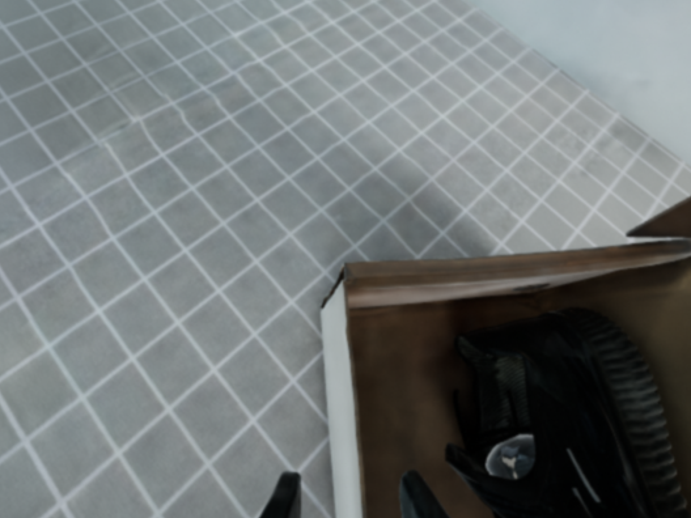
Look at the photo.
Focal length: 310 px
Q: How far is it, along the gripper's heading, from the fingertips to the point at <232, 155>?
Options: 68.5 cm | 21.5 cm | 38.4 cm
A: 21.5 cm
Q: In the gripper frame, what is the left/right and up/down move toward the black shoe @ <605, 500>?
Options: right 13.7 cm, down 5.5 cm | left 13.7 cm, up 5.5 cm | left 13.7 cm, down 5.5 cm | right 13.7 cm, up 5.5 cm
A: right 13.7 cm, down 5.5 cm
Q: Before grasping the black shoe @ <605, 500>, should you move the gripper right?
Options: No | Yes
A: Yes
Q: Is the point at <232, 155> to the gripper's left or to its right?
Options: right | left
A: left
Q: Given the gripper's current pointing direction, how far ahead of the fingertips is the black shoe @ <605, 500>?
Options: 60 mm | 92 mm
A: 60 mm
